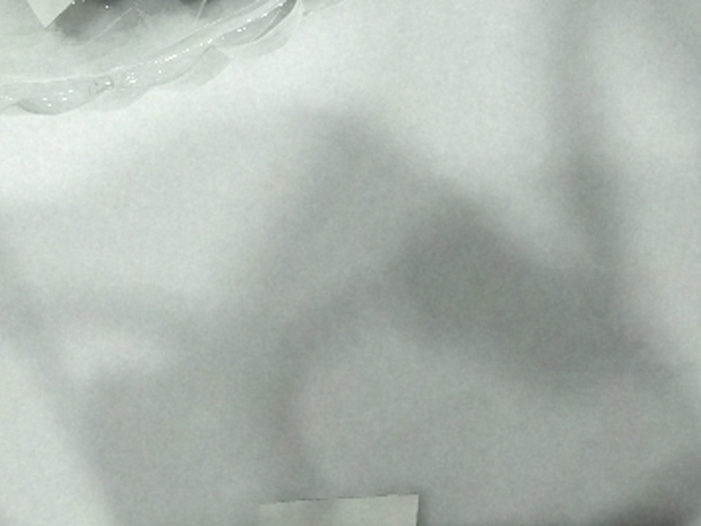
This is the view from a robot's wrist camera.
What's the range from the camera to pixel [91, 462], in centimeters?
14.5
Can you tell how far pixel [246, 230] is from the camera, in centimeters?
13.7
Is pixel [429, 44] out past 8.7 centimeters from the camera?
yes
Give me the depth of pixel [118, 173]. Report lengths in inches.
5.3
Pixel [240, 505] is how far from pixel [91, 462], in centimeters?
3.4
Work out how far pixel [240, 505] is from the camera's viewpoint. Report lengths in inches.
5.8
